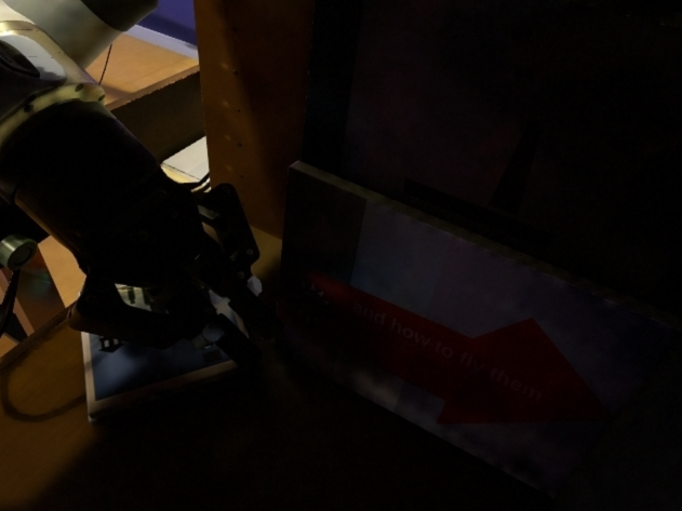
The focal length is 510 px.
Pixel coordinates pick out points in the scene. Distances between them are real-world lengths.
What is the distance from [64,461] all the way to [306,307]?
0.561 ft

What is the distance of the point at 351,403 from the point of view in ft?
1.18

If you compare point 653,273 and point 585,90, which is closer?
point 585,90

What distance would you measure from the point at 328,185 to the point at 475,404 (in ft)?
0.53

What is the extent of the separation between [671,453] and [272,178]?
13.16 inches

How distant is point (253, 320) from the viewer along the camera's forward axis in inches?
13.31

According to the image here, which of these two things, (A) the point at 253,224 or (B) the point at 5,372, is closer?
(B) the point at 5,372

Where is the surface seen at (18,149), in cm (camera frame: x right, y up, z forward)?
(-16.8, 5.5, 26.8)

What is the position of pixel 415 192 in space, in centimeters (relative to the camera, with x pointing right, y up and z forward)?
(4.0, 3.4, 26.8)

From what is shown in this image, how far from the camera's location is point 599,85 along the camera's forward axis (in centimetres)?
19.9

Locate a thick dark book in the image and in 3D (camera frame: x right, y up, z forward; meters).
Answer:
(502, 59), at (0.069, 0.084, 0.212)

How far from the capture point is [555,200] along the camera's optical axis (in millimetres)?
233

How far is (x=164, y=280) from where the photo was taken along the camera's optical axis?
30.3 cm

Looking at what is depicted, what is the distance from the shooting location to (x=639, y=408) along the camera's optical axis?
24.5 cm

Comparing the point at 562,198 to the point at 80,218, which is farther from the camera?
the point at 80,218

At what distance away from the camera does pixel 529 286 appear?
9.87 inches

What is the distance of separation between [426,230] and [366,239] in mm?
38

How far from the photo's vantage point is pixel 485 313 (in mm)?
272
